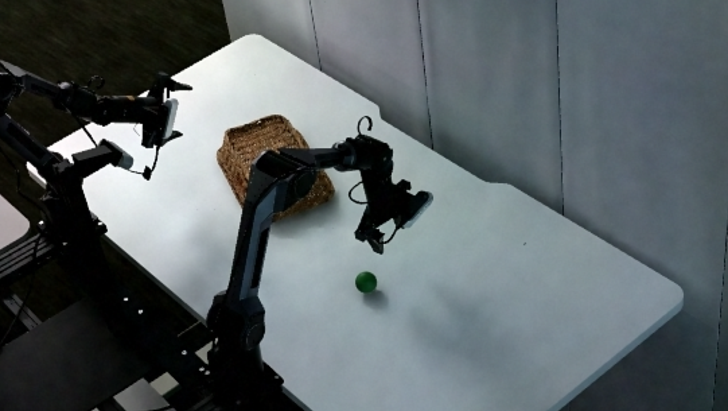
Depth of pixel (545,100) from the viewer?
I'd estimate 2.71 metres.
In this image, is pixel (408,16) over 1.4 metres away from the camera? True or false?
true
Pixel (415,163) is it farther from camera than pixel (711,218)? True or false?
true
Looking at this photo, what's the depth of pixel (460,90)?
It's roughly 2.92 metres from the lens.
Determine whether pixel (329,302) is positioned at a distance of less than 6.5 metres from the camera. True or false?
true
Find the distance between pixel (545,100) and pixel (408,16).
Around 0.40 metres, point to point.
How far is pixel (520,218) from me, looking through this camera?
2.83 metres, roughly.
